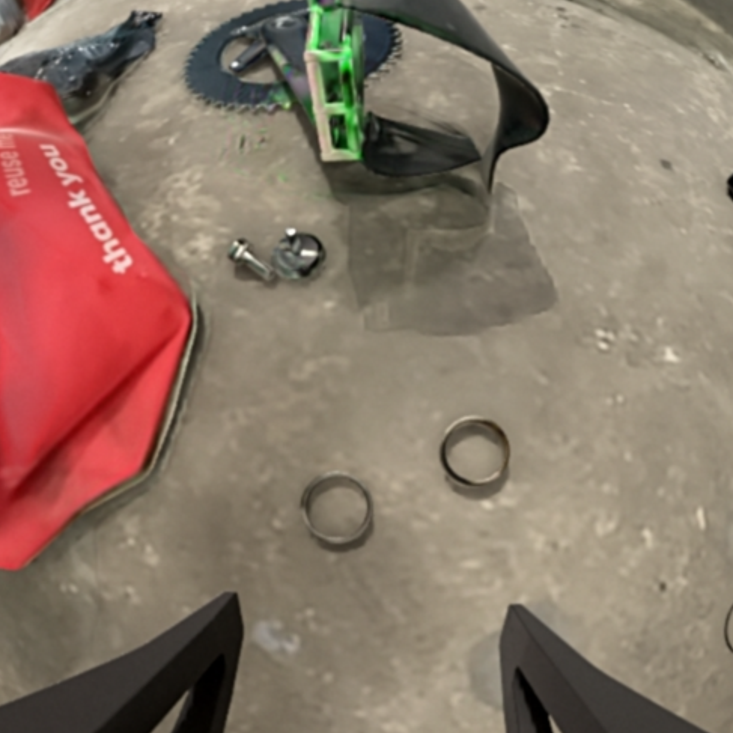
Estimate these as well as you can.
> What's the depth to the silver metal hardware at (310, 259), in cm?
27.5cm
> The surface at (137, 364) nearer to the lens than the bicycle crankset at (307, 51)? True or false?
false
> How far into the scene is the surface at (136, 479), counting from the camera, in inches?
9.2in
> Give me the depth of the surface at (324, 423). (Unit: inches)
9.7in
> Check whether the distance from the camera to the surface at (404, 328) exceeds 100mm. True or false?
true
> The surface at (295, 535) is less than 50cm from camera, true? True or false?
true
